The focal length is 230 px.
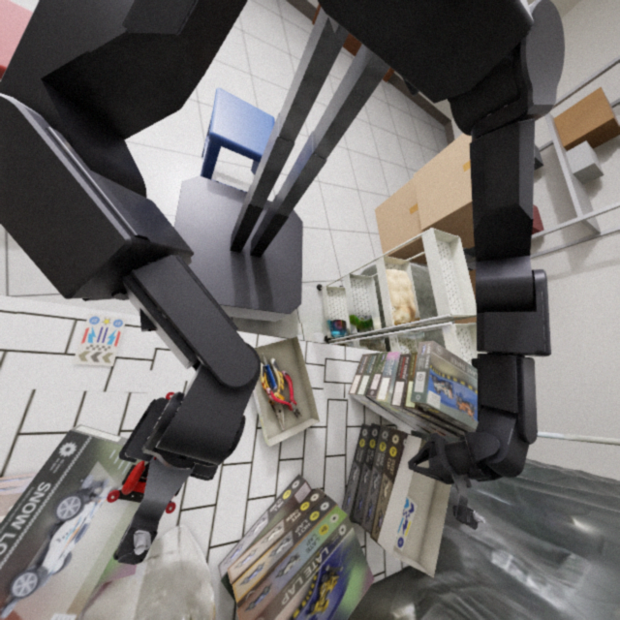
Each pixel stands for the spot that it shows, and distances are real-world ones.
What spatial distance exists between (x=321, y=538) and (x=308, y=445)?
0.196 meters

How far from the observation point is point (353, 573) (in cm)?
44.7

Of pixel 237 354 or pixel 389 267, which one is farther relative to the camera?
pixel 389 267

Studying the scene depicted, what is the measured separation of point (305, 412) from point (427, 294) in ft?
3.787

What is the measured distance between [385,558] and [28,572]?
0.766 m

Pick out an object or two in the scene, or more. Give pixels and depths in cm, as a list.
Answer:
- red toy car [135,475]: 31.4 cm
- trolley [440,245]: 97.4 cm

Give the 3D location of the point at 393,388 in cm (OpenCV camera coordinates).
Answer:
(21.4, 20.2, 59.6)

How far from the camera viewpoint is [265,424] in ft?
1.906

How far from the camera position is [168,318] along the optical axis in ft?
0.703

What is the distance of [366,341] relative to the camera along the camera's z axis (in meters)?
1.314

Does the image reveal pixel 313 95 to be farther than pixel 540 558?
No

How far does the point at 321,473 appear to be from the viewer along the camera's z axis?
623 millimetres

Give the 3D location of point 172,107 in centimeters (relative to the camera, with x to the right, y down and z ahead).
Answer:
(-15.6, -23.1, 26.6)

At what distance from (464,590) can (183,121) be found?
2308mm

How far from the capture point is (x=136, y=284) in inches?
8.54

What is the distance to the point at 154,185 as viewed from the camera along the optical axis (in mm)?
1222

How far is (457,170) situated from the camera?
55.88 inches
